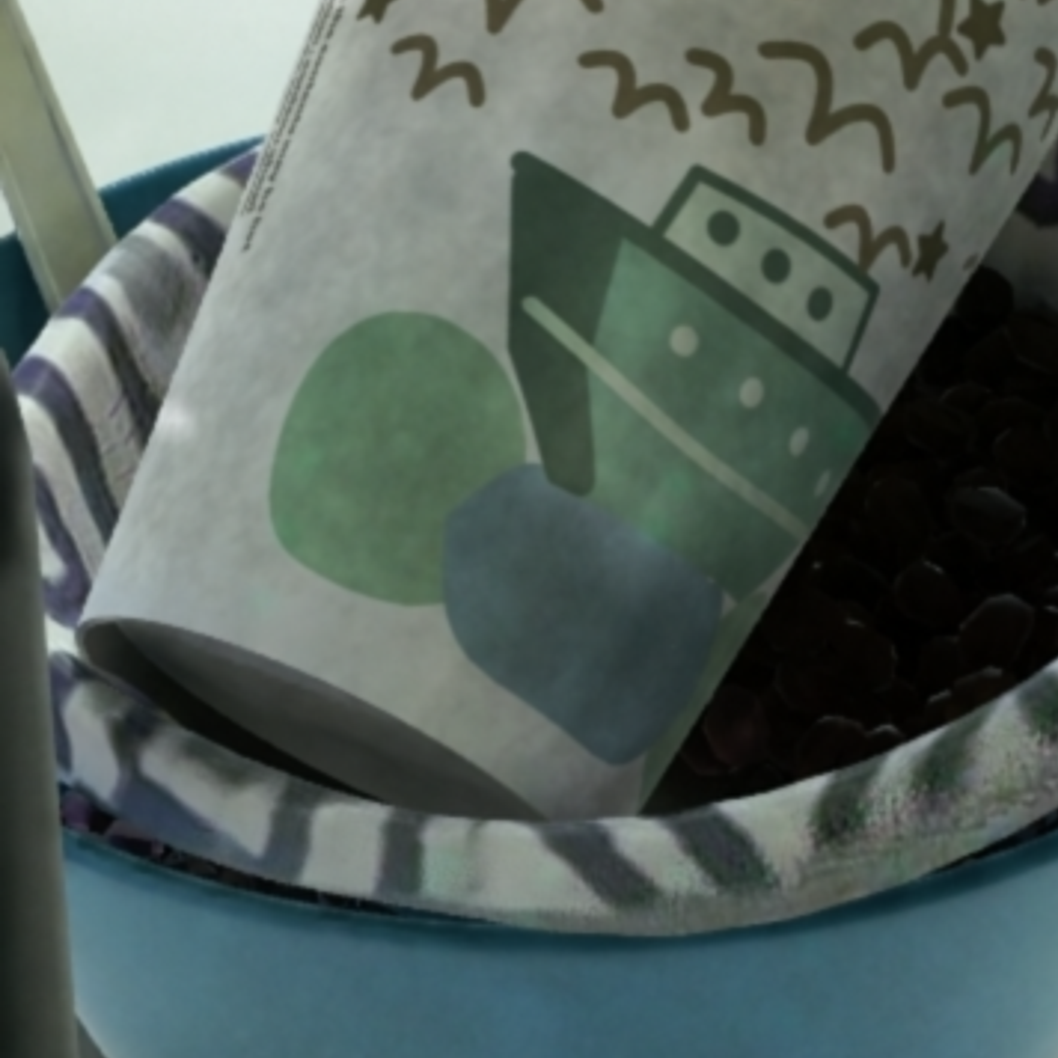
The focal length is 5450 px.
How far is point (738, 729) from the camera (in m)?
0.578
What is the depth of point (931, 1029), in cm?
57.8
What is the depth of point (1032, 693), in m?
0.539
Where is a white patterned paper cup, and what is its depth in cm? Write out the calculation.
Position in the image: (610, 158)
Edge pixels: (273, 120), (921, 353)
Size in pixels = sqrt((921 - 273)**2 + (353 - 120)**2) = 689 px
True size ~ 7.1 cm
Depth = focal length * true size / size in pixels = 5450 * 7.1 / 689 = 56.2 cm
